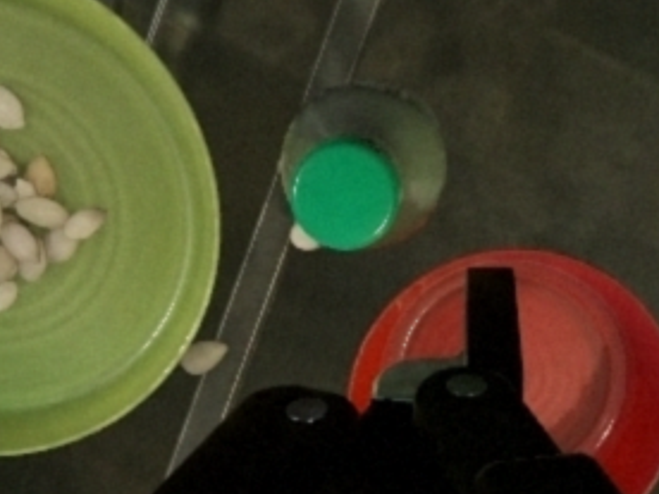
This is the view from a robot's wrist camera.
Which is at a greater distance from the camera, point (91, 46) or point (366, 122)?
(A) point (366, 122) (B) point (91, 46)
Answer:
(B)
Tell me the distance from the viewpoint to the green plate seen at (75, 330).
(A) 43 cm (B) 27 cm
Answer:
(A)
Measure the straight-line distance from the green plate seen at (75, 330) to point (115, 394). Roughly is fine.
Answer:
3 cm.
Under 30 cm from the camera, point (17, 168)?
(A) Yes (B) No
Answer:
(B)
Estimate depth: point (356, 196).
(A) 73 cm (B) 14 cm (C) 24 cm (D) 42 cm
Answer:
(C)
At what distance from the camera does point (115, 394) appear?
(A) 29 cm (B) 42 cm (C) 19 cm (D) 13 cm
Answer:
(B)
